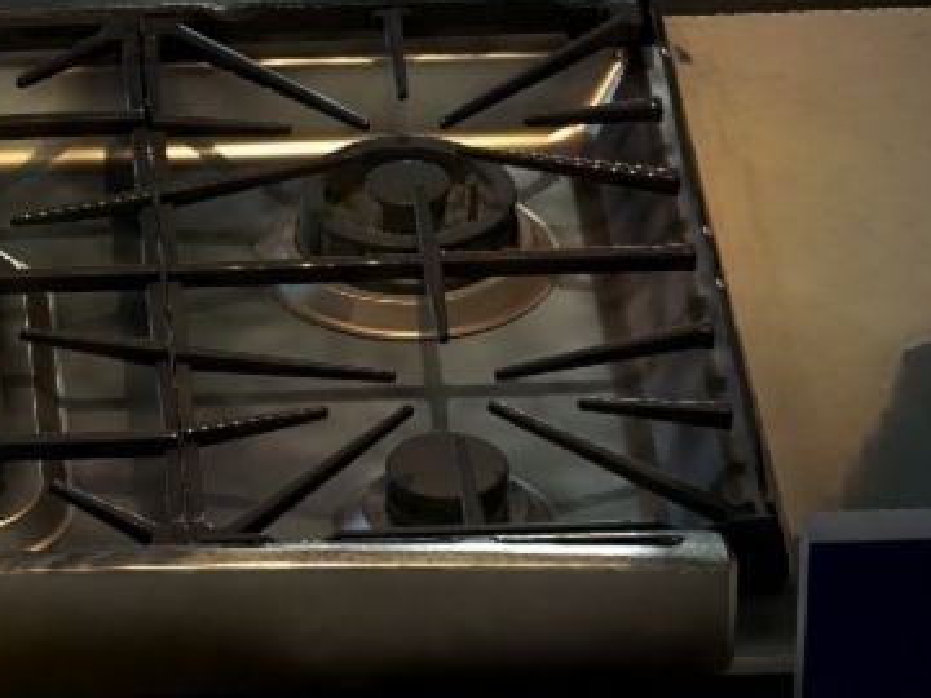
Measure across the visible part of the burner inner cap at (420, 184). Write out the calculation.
True size ≈ 4.5 cm
Endpoints: (365, 184), (452, 184)
Size in pixels = 452 - 365 = 87 px
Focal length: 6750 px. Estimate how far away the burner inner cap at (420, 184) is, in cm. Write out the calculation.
Depth = focal length × true size / size in pixels = 6750 × 4.5 / 87 = 349.1 cm
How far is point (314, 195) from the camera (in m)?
3.477
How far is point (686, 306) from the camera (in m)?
3.381
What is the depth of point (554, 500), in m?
3.306
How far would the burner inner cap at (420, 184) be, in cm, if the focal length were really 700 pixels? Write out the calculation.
Depth = focal length × true size / size in pixels = 700 × 4.5 / 87 = 36.2 cm
